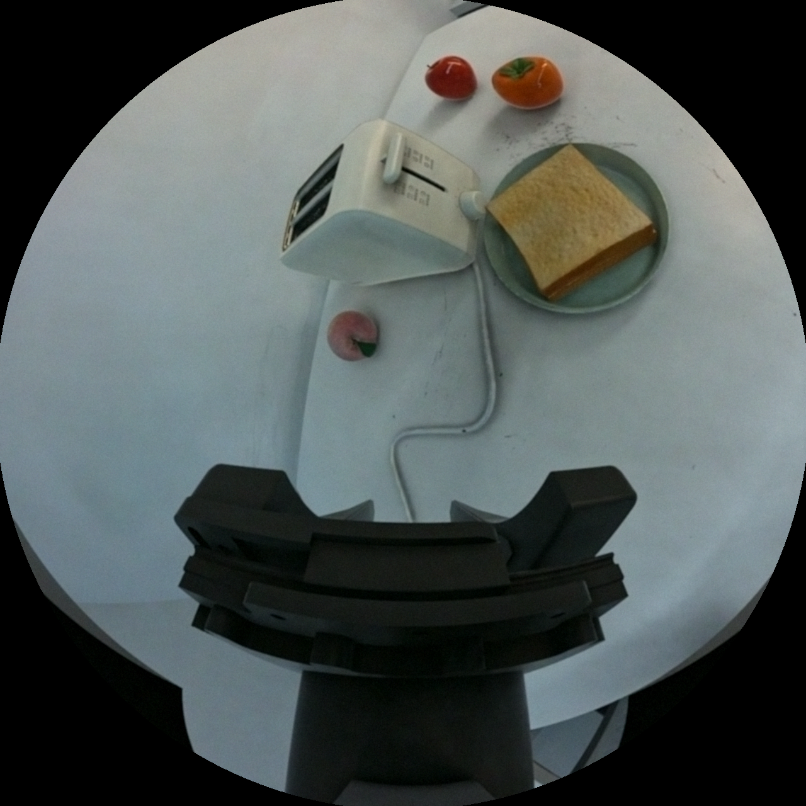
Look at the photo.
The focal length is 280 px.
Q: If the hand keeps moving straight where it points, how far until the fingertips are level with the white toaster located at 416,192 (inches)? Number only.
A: 5.8
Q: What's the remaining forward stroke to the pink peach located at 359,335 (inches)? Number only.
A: 10.8
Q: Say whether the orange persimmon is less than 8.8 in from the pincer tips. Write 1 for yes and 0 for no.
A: 0
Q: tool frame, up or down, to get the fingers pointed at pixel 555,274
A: up
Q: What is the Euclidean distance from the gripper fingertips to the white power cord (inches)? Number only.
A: 6.5
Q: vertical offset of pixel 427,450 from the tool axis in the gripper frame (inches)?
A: down: 3.7
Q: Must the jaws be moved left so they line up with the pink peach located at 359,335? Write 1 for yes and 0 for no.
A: 1
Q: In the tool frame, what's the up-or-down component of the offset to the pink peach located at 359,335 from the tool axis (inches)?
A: up: 0.8
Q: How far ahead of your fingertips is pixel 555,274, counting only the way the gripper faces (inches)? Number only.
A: 3.9
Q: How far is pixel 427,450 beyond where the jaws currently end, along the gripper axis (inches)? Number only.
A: 6.5
